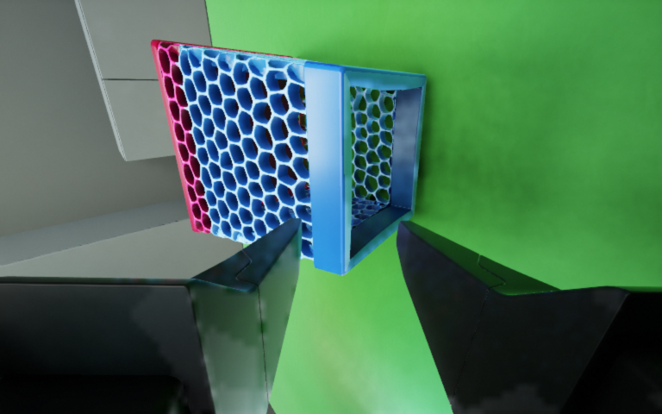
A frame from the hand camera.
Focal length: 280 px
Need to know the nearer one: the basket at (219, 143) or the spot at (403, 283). the basket at (219, 143)
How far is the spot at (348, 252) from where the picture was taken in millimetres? around 139mm
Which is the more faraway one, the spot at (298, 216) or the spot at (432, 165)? the spot at (432, 165)
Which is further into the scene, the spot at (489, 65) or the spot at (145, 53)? the spot at (145, 53)
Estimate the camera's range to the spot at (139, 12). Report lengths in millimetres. around 1360mm
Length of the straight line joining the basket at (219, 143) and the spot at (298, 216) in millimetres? around 72mm
